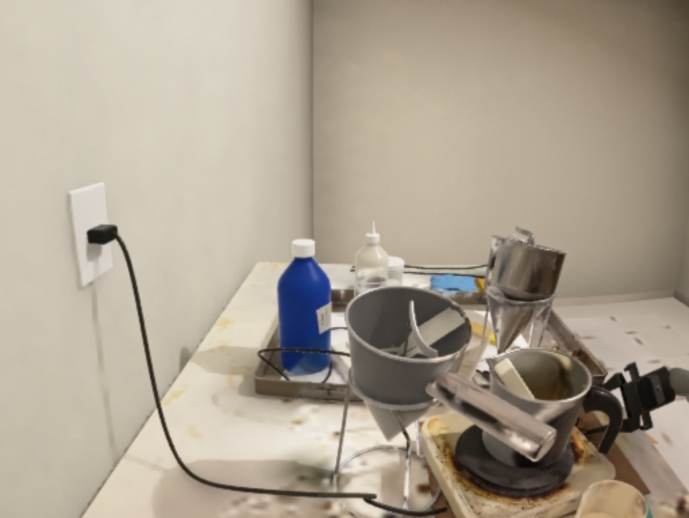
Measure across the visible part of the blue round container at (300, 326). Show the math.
True size: about 9.0 cm
Edge pixels: (276, 303), (330, 303)
Size in pixels = 330 - 276 = 54 px
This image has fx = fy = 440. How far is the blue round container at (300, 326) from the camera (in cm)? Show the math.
Depth = focal length * true size / size in pixels = 440 * 9.0 / 54 = 73.3 cm
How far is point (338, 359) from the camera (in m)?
0.76
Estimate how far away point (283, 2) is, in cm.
175.5
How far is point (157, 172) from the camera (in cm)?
68.3
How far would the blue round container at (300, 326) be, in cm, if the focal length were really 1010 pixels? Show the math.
Depth = focal length * true size / size in pixels = 1010 * 9.0 / 54 = 168.3 cm
